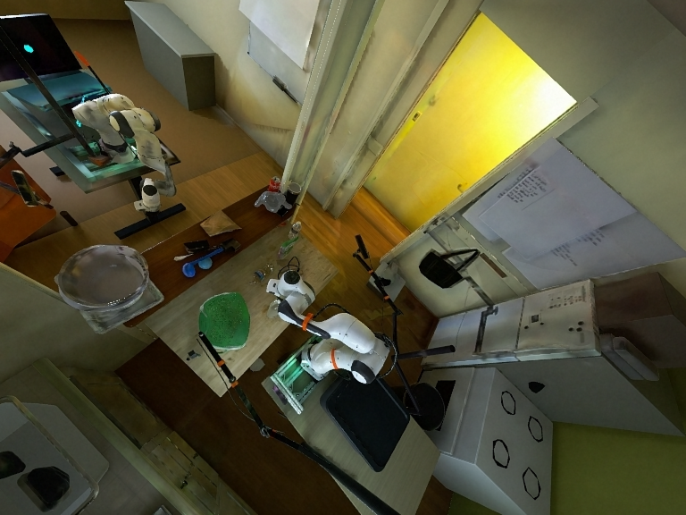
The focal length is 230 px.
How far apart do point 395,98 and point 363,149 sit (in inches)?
21.17

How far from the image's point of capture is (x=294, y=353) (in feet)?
4.964

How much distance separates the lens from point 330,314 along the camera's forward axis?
2569 mm

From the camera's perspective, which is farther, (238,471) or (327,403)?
(238,471)

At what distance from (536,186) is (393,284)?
5.476ft

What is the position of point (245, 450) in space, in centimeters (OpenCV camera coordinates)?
(-75.5, 148.5, 179.6)

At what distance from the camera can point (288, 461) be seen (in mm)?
1871

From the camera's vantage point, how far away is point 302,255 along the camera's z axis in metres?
1.722

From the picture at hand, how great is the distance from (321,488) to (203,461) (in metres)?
0.951

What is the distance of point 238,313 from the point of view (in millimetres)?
1168

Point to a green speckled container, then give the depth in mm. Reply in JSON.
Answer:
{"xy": [207, 321], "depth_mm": 1093}

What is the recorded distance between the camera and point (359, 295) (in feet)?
9.269

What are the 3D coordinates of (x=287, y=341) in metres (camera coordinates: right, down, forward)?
(-0.543, 0.812, 2.263)

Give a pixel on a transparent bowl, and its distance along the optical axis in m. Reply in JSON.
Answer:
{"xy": [79, 282], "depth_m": 0.920}

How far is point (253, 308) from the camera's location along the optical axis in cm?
142.1

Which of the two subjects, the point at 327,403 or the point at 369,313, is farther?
the point at 369,313

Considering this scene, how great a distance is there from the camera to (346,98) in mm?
2160

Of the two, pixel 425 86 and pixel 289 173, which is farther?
pixel 425 86

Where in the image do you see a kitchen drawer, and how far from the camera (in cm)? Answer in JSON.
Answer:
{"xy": [164, 444], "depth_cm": 134.3}

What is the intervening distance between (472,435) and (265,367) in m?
1.713
